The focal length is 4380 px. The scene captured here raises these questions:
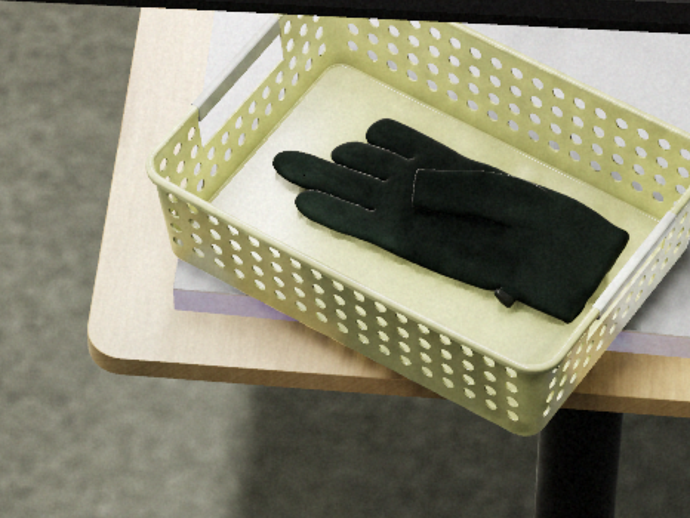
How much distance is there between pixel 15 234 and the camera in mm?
3471

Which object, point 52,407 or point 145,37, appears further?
point 52,407

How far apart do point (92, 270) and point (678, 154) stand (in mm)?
932

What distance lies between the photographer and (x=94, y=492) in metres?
3.310

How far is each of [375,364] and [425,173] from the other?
0.124 meters

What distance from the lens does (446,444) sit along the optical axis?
333.3cm

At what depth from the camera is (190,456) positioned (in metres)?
3.330

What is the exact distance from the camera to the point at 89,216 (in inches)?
137.06

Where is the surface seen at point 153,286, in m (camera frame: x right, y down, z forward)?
(-0.116, 0.017, 2.654)

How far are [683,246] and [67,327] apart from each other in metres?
0.887

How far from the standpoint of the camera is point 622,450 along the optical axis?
332.7 centimetres

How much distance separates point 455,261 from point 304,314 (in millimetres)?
99

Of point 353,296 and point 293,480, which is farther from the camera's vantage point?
point 293,480

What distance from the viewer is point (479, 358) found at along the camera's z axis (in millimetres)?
2511

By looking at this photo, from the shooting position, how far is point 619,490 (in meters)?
3.303

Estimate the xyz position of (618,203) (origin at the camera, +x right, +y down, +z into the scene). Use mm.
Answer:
(166, -34, 2665)

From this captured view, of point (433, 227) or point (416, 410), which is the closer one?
point (433, 227)
